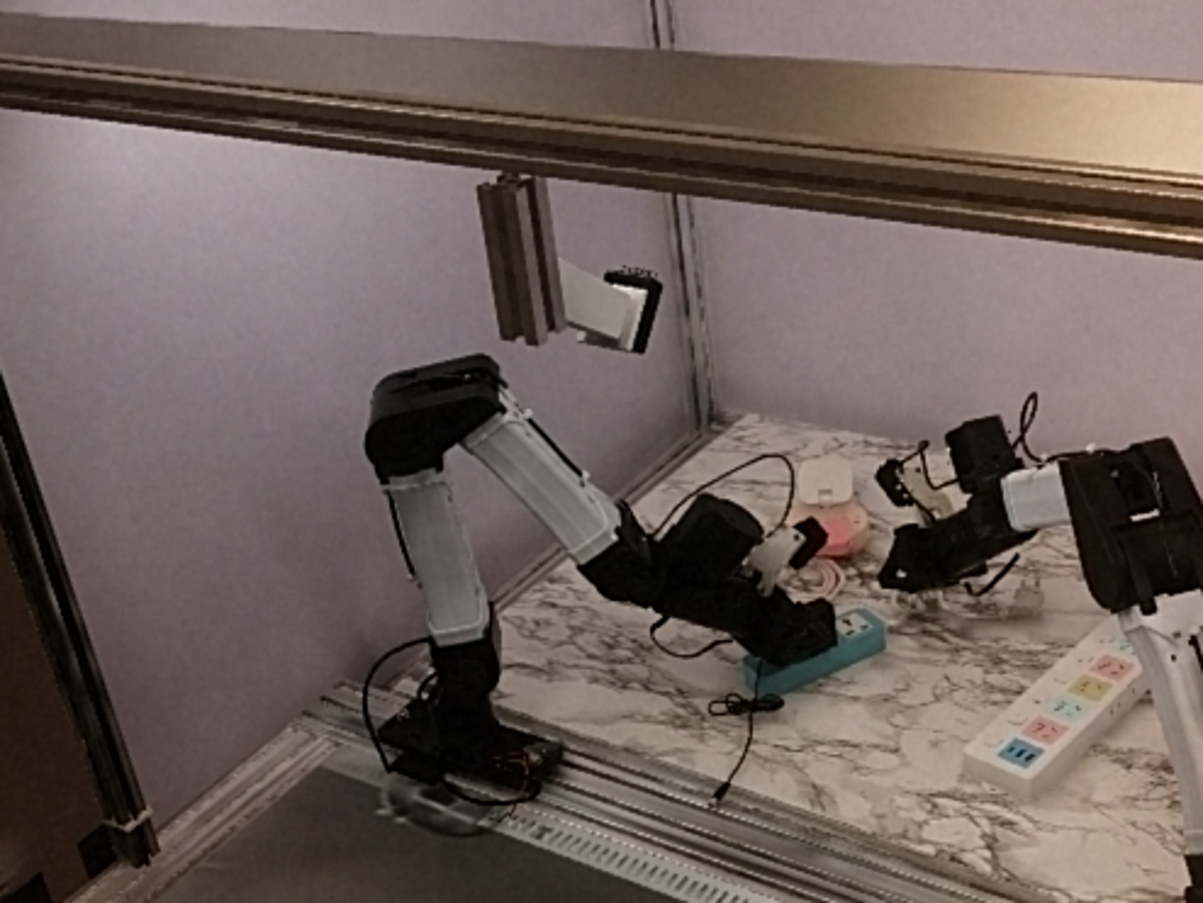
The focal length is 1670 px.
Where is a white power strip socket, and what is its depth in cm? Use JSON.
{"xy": [1004, 748], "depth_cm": 158.4}
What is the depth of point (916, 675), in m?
1.751
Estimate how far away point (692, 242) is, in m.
2.259
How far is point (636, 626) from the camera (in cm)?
188.7
